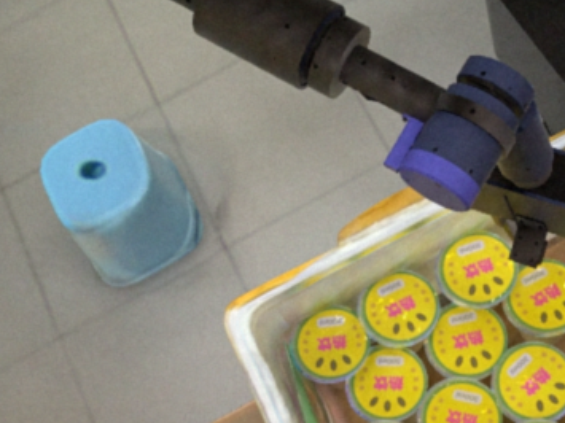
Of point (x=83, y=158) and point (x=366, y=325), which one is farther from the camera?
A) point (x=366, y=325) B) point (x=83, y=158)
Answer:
B)
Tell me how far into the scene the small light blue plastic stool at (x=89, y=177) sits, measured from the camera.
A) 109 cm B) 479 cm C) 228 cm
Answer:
C)
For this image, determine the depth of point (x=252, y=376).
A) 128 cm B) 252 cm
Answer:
A)
